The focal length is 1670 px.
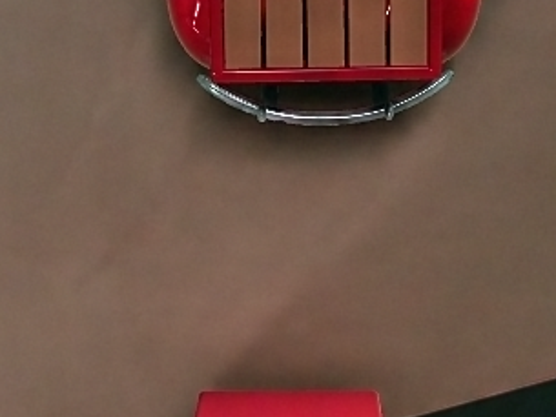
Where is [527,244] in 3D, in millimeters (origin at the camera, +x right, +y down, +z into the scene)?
(43, 6, 285)

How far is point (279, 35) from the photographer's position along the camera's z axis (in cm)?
25.4

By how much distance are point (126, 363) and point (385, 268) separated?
0.157 ft

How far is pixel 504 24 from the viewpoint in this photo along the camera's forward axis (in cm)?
27.9

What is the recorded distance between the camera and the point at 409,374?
0.946 feet

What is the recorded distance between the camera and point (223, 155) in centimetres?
28.3

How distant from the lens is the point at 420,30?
0.25 metres

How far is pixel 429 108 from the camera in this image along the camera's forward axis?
0.28 meters

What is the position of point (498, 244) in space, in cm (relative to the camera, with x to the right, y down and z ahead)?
(3.8, 0.6, 28.5)

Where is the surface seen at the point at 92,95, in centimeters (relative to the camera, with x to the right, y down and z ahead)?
(-3.1, -1.9, 28.1)

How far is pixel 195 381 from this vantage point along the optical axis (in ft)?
0.95

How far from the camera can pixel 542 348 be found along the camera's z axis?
288mm

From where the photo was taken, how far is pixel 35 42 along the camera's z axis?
0.919 feet
